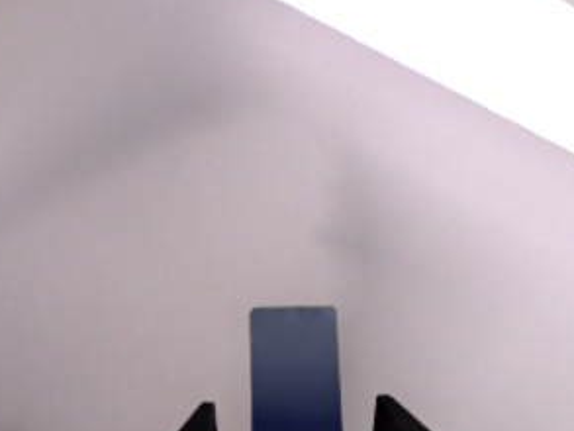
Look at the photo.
- Find the depth of the blue rectangular slab at column 302, row 353.
a: 0.06 metres
b: 0.12 metres
- b
- How far is pixel column 263, row 367 from me, looking through this camera?
a: 0.11 metres
b: 0.21 metres
- a
- camera to pixel column 281, row 412 distance pls
a: 0.23 metres
b: 0.32 metres
c: 0.11 metres
d: 0.16 metres
- c
- How far does the camera sit from pixel column 206, row 426?
a: 0.09 metres
b: 0.15 metres
- a
